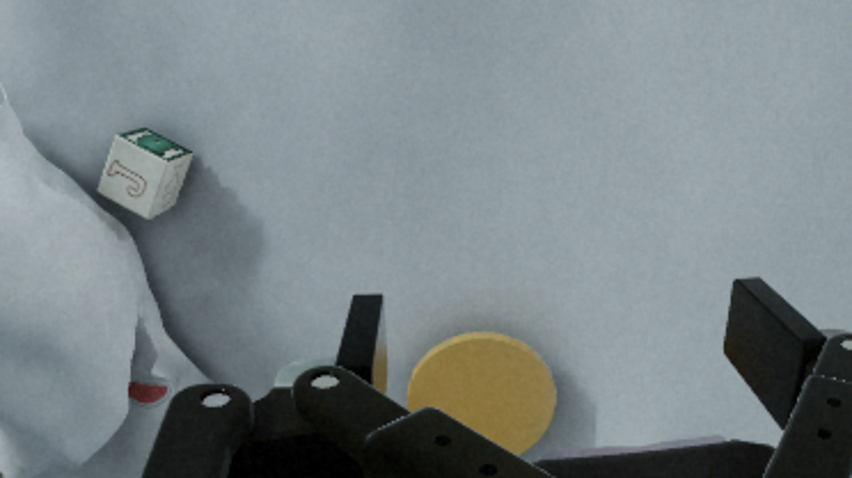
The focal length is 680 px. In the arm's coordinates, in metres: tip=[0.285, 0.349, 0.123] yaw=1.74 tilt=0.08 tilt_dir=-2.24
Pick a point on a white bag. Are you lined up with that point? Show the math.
White bag: pixel (74, 277)
Going straight down, the gripper lands at: (516, 190)
Error right in the picture ~ -0.184 m
Error up in the picture ~ -0.020 m
Picture right, in the arm's axes = (cos(yaw), sin(yaw)) = (cos(1.74), sin(1.74)) = (-0.168, 0.986)
Picture up, in the arm's axes = (-sin(yaw), cos(yaw)) = (-0.986, -0.168)
Move = error right * picture right + error up * picture up = -0.184 * (-0.168, 0.986) + (-0.020) * (-0.986, -0.168) = (0.051, -0.178) m
Target = tip + move = (0.285, 0.349) + (0.051, -0.178) = (0.336, 0.171) m
Distance to move = sqrt(0.051**2 + (-0.178)**2) = 0.185 m
Lined up (within 0.02 m)? 0.185 >= 0.02, so no
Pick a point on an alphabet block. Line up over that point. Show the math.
Alphabet block: pixel (127, 174)
Going straight down, the gripper lands at: (516, 190)
Error right in the picture ~ -0.176 m
Error up in the picture ~ 0.015 m
Picture right, in the arm's axes = (cos(yaw), sin(yaw)) = (cos(1.74), sin(1.74)) = (-0.168, 0.986)
Picture up, in the arm's axes = (-sin(yaw), cos(yaw)) = (-0.986, -0.168)
Move = error right * picture right + error up * picture up = -0.176 * (-0.168, 0.986) + 0.015 * (-0.986, -0.168) = (0.015, -0.176) m
Target = tip + move = (0.285, 0.349) + (0.015, -0.176) = (0.300, 0.173) m
Distance to move = sqrt(0.015**2 + (-0.176)**2) = 0.177 m
Lined up to begin with (within 0.02 m)? 0.177 >= 0.02, so no
